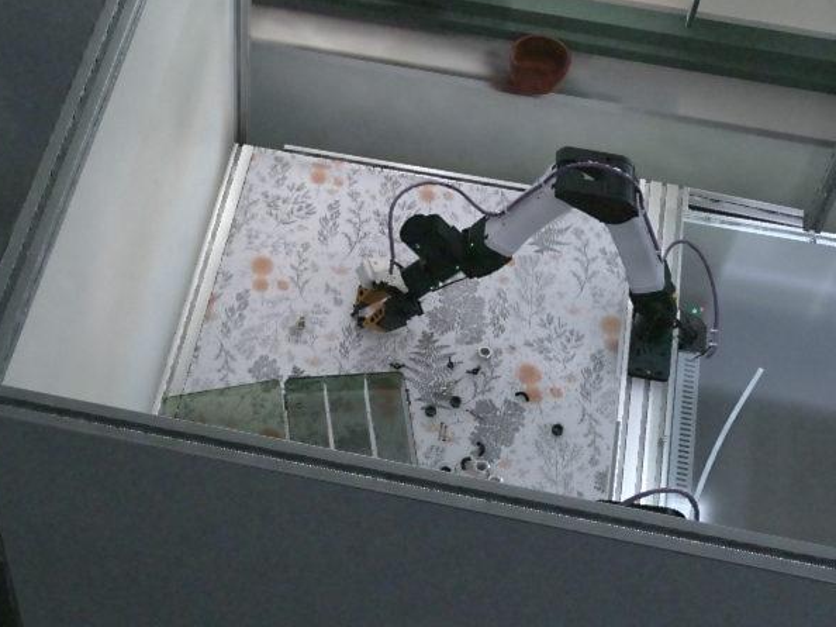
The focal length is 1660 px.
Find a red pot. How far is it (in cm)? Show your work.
Position in the image: (531, 69)
Edge pixels: (509, 64), (570, 64)
Span in the image = 570 - 509 = 61 px
Real span: about 11.4 cm
Distance from the camera = focal length * real span / span in the image = 1660 * 11.4 / 61 = 310.2 cm
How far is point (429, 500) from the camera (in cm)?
153.8
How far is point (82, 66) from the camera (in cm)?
186.5
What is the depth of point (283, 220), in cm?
294.3
